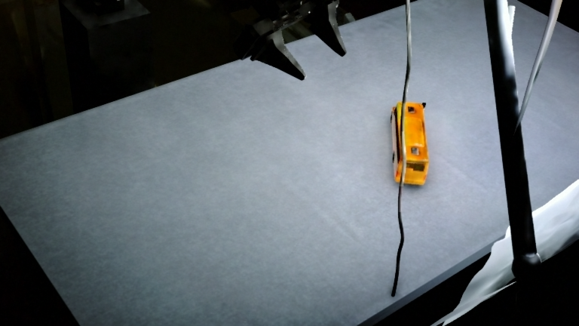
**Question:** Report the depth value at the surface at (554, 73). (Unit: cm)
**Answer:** 143.9

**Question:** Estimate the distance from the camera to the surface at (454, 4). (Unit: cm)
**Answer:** 163.3

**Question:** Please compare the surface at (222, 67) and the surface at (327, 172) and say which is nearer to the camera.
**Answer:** surface at (327, 172)

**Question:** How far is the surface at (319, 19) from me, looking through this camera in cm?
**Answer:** 107.8

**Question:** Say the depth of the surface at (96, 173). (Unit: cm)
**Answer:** 111.2

